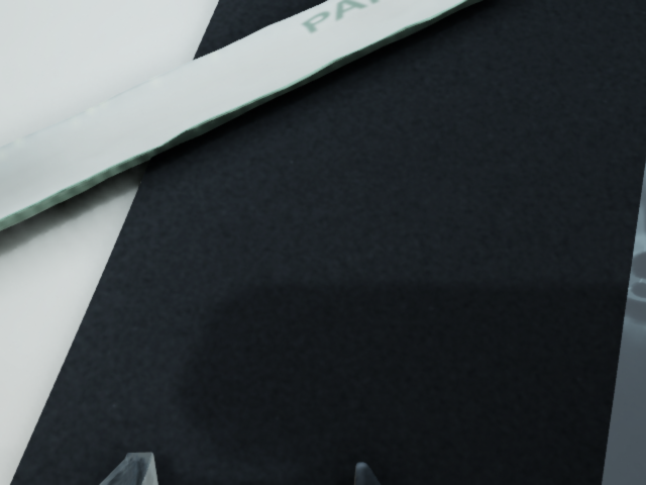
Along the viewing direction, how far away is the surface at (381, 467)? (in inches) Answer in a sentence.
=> The surface at (381, 467) has a depth from the camera of 4.4 in.
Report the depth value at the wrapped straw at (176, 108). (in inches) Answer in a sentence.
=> From where the picture was taken, the wrapped straw at (176, 108) is about 4.8 in away.
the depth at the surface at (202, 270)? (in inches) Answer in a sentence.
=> The distance between the lens and the surface at (202, 270) is 4.8 in.
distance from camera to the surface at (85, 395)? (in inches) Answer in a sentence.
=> The surface at (85, 395) has a depth from the camera of 4.5 in.
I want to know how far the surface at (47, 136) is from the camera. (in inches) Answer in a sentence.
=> In camera coordinates, the surface at (47, 136) has a depth of 4.7 in.
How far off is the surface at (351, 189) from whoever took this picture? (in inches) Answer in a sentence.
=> The estimated depth of the surface at (351, 189) from the camera is 5.0 in.
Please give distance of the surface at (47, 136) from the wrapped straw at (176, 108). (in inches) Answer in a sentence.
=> The actual distance between the surface at (47, 136) and the wrapped straw at (176, 108) is close to 0.8 in.
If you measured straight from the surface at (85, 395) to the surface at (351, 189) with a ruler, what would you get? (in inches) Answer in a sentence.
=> In the real scene, the surface at (85, 395) and the surface at (351, 189) are separated by 2.2 in, point to point.
